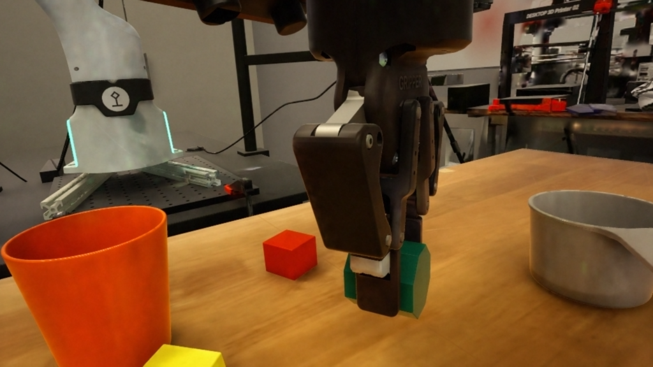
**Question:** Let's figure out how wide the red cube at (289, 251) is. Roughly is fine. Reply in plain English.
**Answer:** Roughly 5 cm.

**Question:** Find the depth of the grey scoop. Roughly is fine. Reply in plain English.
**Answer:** 23 cm or so.

